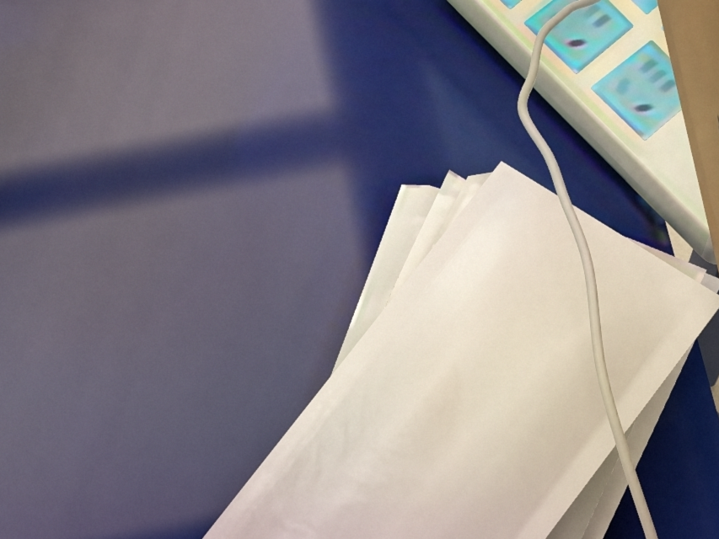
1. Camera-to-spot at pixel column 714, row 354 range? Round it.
That's 145 cm.
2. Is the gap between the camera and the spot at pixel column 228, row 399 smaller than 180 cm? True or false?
true
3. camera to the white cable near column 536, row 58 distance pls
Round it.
Looks like 72 cm.
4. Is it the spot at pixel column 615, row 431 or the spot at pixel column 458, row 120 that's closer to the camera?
The spot at pixel column 615, row 431 sits closer.
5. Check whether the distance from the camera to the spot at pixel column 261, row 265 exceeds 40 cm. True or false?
true
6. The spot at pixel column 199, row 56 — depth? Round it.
I'd say 83 cm.
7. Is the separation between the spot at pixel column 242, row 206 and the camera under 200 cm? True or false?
true
